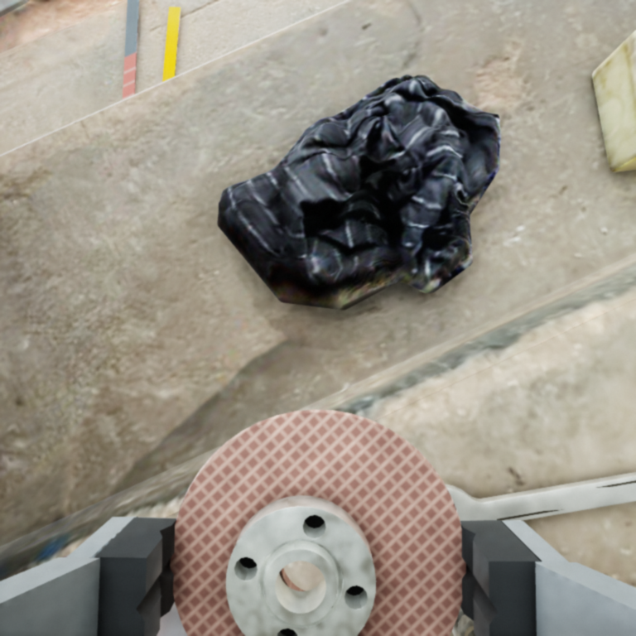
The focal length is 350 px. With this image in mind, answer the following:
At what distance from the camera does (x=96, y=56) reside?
405mm

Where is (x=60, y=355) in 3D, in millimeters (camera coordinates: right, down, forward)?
(-173, 25, 238)

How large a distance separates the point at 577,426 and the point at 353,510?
0.548 ft

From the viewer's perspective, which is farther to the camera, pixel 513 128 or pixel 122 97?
pixel 122 97

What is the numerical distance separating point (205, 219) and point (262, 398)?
12.8cm

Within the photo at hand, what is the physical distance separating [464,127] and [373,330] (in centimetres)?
12.9

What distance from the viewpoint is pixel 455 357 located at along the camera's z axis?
0.651ft

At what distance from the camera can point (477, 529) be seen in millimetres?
74

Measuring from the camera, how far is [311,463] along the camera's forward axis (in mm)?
77

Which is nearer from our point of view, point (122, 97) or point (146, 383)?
point (146, 383)

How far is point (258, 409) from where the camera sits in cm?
23.0

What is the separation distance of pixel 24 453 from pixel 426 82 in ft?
1.11

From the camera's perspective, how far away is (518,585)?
0.06m

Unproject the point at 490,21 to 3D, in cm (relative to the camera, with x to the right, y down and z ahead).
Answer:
(12.2, -20.9, 25.1)

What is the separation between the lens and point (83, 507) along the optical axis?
0.23 m

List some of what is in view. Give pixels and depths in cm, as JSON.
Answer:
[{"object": "dark striped rag", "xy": [384, 165], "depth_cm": 19.6}, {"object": "yellow strip", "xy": [171, 45], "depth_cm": 40.1}, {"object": "light grey metal disc", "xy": [345, 565], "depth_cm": 7.1}]

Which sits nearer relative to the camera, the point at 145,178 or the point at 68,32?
the point at 145,178

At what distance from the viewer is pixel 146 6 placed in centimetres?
40.9
